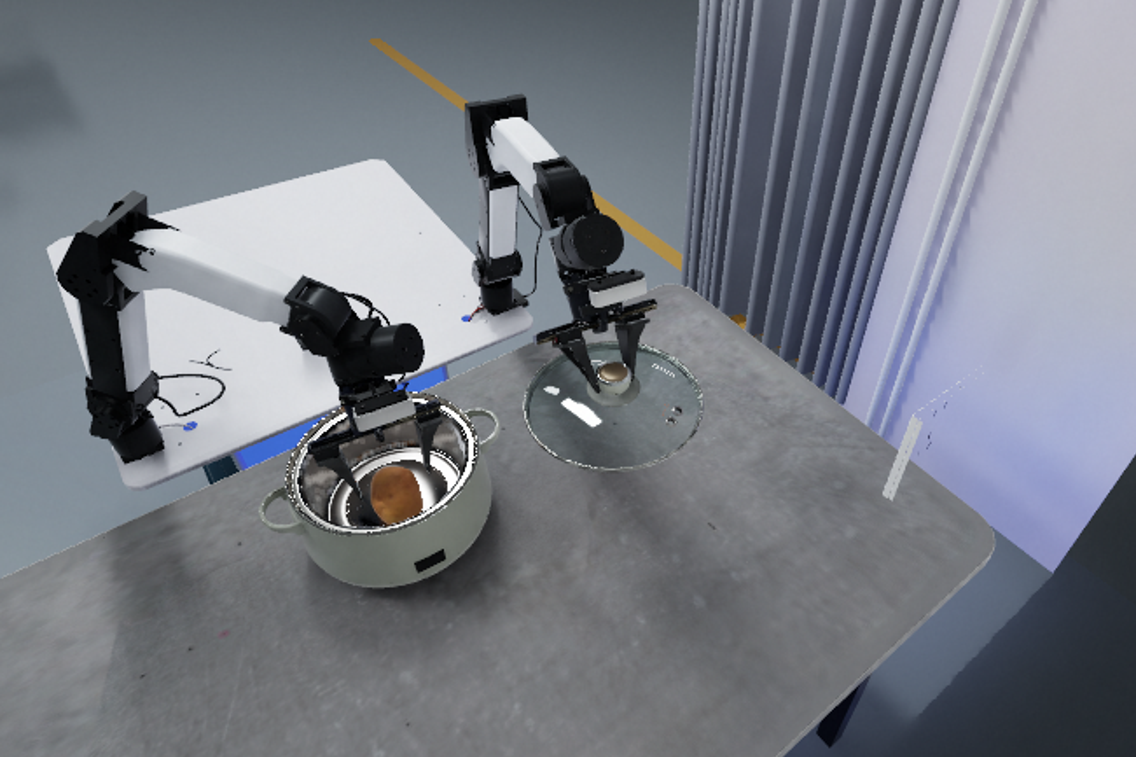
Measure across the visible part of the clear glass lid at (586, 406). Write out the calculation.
Physical span ≈ 23.5 cm
Edges: (522, 406), (704, 406)
Apparent span = 704 - 522 = 182 px
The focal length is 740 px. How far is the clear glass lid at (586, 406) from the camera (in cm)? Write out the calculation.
Depth = focal length × physical span / apparent span = 740 × 23.5 / 182 = 95.5 cm
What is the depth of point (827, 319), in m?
2.175
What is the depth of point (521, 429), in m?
1.188
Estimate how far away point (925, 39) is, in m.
1.594
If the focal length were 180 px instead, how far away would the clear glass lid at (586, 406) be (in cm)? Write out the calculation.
Depth = focal length × physical span / apparent span = 180 × 23.5 / 182 = 23.2 cm
